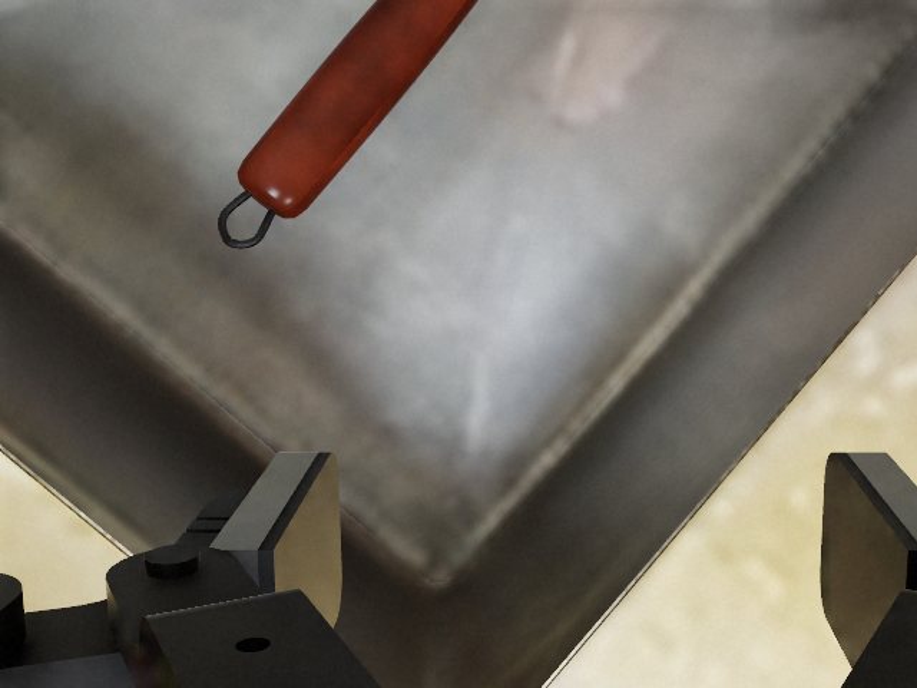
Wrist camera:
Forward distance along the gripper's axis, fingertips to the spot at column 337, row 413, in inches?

15.2 in

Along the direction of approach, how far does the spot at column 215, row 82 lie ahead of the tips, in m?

0.410 m

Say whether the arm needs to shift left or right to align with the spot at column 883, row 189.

Right

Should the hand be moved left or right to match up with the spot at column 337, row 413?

Left

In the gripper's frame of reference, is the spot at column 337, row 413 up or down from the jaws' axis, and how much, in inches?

Down 3.5 in

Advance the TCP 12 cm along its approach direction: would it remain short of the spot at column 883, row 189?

Yep

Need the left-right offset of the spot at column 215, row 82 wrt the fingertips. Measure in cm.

Left 14.7 cm

